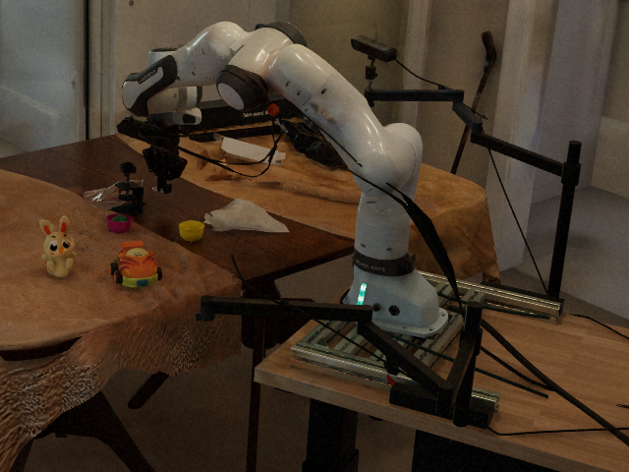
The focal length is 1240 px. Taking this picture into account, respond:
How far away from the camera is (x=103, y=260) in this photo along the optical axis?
107.22 inches

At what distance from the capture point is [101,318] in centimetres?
245.5

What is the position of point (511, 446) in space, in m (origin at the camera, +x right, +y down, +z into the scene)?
(0.352, 0.377, 2.215)

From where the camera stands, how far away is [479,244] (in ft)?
10.700

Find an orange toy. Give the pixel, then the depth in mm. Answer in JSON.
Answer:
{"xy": [133, 266], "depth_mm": 2582}

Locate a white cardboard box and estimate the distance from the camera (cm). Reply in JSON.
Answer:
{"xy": [236, 147], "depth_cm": 334.5}

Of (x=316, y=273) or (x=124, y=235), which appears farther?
(x=316, y=273)

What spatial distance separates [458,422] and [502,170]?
97.27 inches

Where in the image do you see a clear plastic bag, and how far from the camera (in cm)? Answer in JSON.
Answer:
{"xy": [96, 198], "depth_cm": 301.9}

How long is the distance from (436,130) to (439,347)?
2.463 m

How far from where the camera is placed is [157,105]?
2817 millimetres

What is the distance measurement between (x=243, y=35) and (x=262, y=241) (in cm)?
54.6

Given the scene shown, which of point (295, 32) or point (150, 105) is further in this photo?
point (150, 105)

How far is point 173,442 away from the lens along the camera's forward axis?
137.00 inches

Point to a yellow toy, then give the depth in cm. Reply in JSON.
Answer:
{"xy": [62, 243], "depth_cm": 259.0}

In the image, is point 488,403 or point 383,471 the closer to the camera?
point 488,403

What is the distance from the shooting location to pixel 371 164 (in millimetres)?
2359

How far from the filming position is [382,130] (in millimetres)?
2407

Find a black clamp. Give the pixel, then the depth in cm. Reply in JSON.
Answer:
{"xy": [134, 197], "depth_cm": 300.2}

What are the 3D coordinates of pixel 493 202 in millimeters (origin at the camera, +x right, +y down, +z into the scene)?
(676, -128, 4673)

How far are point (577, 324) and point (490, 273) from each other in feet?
2.058

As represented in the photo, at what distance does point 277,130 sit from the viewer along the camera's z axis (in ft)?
11.987
